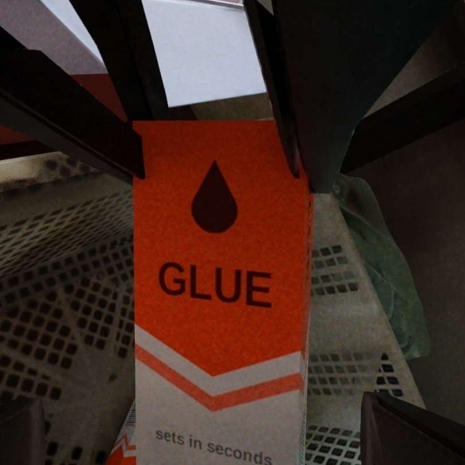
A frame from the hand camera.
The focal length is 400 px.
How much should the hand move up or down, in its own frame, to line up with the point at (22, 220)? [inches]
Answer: up 0.5
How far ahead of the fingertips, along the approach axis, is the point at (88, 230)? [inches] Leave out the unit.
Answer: 10.2
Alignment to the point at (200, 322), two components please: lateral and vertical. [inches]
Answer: left 0.1 and up 0.6
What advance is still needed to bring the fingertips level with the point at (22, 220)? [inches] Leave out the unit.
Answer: 6.4
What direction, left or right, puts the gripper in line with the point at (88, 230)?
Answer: left
